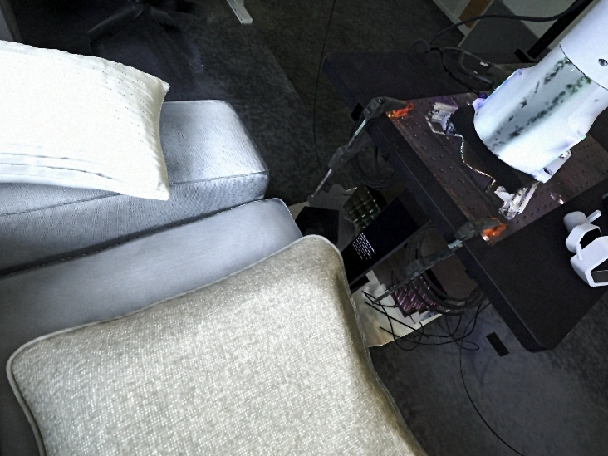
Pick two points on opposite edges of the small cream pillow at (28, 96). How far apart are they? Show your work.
Actual size ≈ 22.3 cm
Opposite edges: (21, 182), (33, 46)
Size in the image = √((33 − 21)² + (182 − 46)²) = 137 px
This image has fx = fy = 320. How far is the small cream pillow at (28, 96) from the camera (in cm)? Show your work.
Depth = focal length × actual size / size in the image = 320 × 22.3 / 137 = 52.1 cm
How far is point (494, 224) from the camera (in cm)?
47.1
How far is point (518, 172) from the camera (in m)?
0.52
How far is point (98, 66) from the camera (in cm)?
54.9
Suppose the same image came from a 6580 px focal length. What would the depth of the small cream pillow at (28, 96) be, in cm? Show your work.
Depth = focal length × actual size / size in the image = 6580 × 22.3 / 137 = 1071.1 cm
